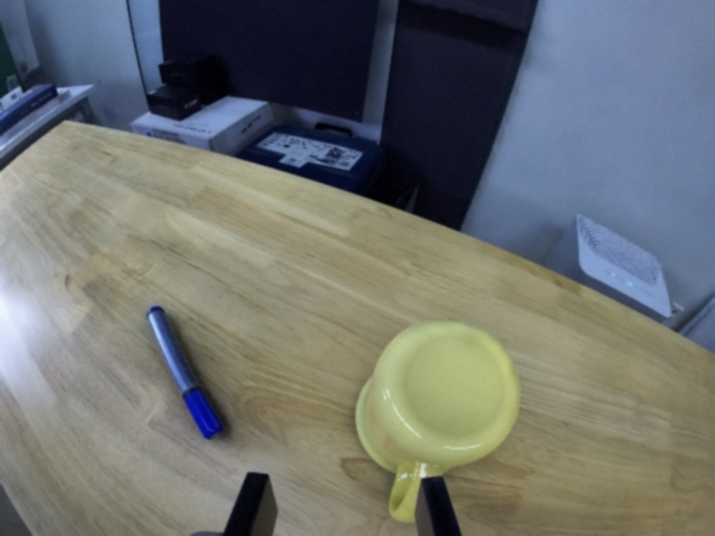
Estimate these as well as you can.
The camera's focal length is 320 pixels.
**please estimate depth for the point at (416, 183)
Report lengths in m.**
Close to 0.89 m.

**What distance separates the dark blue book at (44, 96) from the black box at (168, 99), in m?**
It's about 0.45 m.

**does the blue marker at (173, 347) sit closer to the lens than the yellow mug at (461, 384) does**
no

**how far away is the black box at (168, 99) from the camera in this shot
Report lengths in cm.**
I'd say 74 cm.

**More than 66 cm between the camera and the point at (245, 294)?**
no

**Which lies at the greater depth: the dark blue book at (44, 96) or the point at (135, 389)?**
It's the dark blue book at (44, 96).

